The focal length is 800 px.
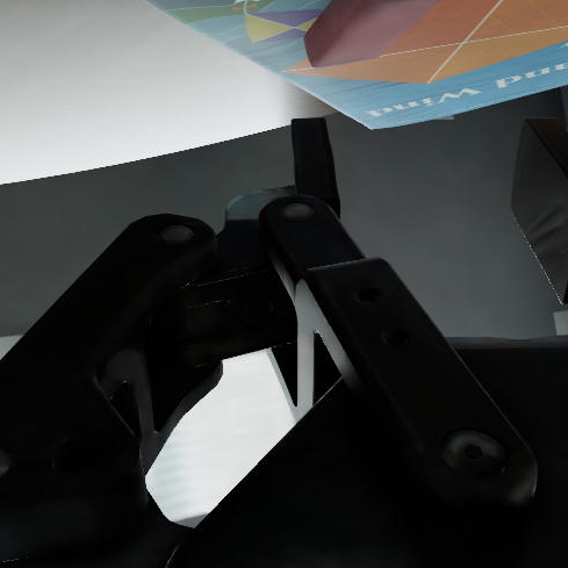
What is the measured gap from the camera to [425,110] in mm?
352

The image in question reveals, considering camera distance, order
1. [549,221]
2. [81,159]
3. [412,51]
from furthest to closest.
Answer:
[81,159] > [412,51] > [549,221]

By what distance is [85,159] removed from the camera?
507 millimetres

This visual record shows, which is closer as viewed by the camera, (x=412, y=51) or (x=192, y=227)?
(x=192, y=227)

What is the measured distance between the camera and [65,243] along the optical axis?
78.54 inches

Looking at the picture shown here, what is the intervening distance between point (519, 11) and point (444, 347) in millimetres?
180

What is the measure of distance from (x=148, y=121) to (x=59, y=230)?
163.2 cm

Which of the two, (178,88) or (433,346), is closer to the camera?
(433,346)

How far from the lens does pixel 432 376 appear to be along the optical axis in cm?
8.3

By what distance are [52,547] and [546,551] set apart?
0.048m

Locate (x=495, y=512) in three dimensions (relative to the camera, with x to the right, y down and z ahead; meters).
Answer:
(0.019, 0.020, 0.070)

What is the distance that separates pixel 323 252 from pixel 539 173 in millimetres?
62

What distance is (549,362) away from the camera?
96 mm

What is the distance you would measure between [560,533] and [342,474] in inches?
0.85

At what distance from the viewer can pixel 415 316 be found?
9.2 cm

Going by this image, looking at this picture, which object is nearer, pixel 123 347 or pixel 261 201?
pixel 123 347

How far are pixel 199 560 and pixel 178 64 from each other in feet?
0.964

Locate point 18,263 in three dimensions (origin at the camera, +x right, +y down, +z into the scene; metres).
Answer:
(-0.637, -0.050, 1.940)

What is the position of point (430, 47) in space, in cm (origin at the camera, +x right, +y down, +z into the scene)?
(4.7, -7.6, 25.6)

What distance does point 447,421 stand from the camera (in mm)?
78

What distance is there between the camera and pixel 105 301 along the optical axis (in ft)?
0.339

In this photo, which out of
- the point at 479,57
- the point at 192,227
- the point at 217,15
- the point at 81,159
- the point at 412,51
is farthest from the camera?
the point at 81,159

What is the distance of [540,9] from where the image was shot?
237mm
